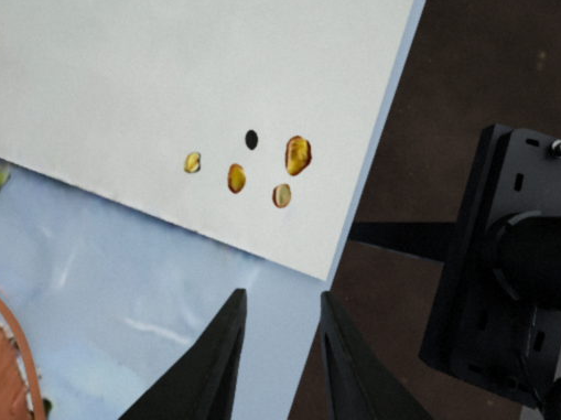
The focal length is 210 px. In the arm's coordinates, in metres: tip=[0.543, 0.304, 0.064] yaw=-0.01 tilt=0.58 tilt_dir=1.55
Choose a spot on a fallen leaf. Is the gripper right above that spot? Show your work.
Fallen leaf: at (281, 194)
Spot straight below the gripper: (282, 262)
Error right in the image ≈ -0.003 m
Error up in the image ≈ 0.059 m
Image right, in the arm's axes = (cos(yaw), sin(yaw)) = (cos(-0.01), sin(-0.01)) = (1.000, -0.010)
Image up, in the arm's axes = (-sin(yaw), cos(yaw)) = (0.010, 1.000)
Move = error right × image right + error up × image up = -0.003 × (1.000, -0.010) + 0.059 × (0.010, 1.000) = (-0.002, 0.059) m
Goal = tip + move = (0.543, 0.304) + (-0.002, 0.059) = (0.541, 0.363) m
Distance to move = √((-0.002)² + 0.059²) = 0.059 m
Lined up (within 0.02 m)? 0.059 ≥ 0.02, so no
